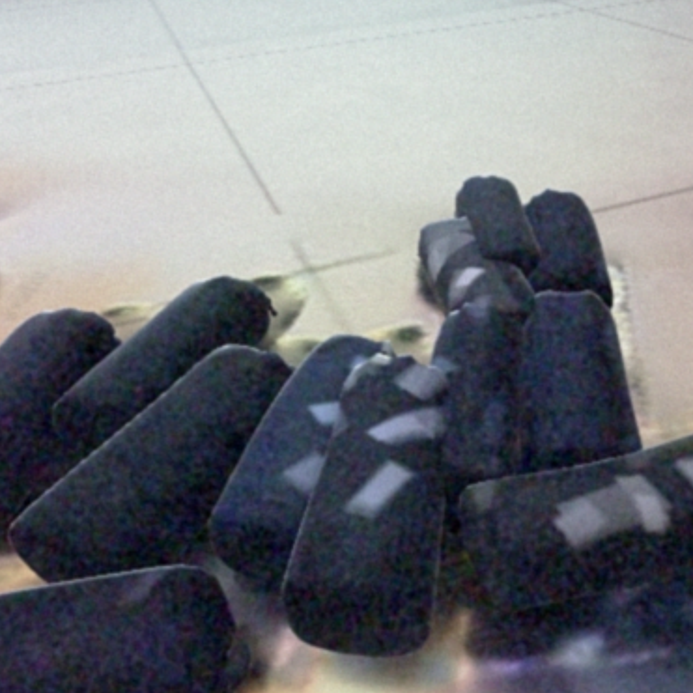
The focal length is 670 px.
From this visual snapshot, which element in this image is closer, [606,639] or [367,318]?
[606,639]

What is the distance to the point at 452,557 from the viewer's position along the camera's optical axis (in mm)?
334

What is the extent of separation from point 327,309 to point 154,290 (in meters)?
0.155

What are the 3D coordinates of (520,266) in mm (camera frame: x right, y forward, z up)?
(124, 466, 57)

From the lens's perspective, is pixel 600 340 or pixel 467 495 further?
pixel 600 340

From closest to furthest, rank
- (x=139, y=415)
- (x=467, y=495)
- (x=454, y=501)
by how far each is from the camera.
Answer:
(x=467, y=495) → (x=454, y=501) → (x=139, y=415)

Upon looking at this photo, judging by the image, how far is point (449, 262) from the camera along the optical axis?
1.560 ft

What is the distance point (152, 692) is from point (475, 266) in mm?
320

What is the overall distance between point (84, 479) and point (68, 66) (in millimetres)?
1144

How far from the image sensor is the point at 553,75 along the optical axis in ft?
3.292

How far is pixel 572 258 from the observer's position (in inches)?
17.92

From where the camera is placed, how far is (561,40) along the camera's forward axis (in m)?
1.176

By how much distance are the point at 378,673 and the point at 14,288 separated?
47.6 centimetres

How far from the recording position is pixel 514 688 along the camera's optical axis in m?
0.277

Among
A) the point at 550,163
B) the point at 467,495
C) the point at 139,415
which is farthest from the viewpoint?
the point at 550,163

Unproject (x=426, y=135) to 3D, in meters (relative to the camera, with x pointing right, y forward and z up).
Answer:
(0.103, 0.836, 0.262)

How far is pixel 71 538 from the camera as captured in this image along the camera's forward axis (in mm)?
306

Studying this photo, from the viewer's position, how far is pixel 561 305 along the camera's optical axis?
0.412m

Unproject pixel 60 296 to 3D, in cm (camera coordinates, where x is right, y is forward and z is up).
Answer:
(-23.6, 59.2, 4.2)

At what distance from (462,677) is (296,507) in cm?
10.4

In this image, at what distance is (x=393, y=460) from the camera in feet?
0.996

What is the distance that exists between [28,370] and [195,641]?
0.704 ft

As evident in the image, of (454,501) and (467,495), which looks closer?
(467,495)
